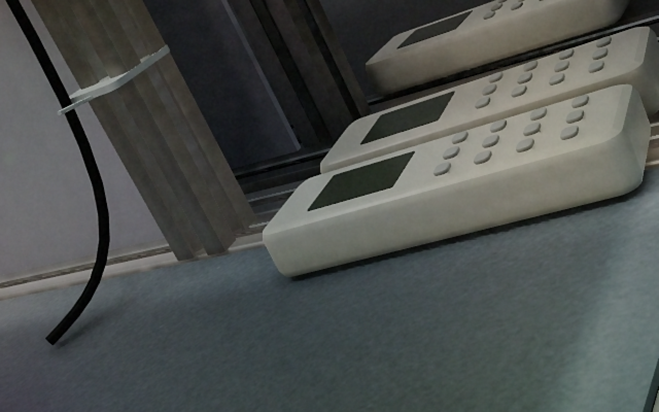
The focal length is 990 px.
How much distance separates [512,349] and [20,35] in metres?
0.305

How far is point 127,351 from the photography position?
380 millimetres

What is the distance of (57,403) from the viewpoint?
36.6 cm

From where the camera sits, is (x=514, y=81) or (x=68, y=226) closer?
(x=514, y=81)

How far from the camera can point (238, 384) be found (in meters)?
0.314

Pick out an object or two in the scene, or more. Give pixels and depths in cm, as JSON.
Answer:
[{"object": "white remote", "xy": [556, 171], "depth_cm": 30.9}, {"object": "black cable", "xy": [54, 337], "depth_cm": 41.6}]

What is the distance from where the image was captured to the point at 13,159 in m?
0.514

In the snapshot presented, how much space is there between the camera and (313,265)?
359mm

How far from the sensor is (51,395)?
0.375 m

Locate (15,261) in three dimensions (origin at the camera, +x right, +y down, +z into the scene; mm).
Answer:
(-177, 31, 559)

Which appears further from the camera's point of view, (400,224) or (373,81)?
(373,81)

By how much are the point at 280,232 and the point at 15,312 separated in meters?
0.195

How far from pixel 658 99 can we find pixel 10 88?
0.306 metres

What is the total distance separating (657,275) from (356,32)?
500mm

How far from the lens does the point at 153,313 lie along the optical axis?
0.403 m

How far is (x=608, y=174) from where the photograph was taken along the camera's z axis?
303 millimetres

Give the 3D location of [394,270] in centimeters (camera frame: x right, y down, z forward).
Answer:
(2.2, 2.2, 33.7)

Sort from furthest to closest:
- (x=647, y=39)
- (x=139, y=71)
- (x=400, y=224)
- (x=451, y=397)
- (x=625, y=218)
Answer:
(x=139, y=71), (x=647, y=39), (x=400, y=224), (x=625, y=218), (x=451, y=397)
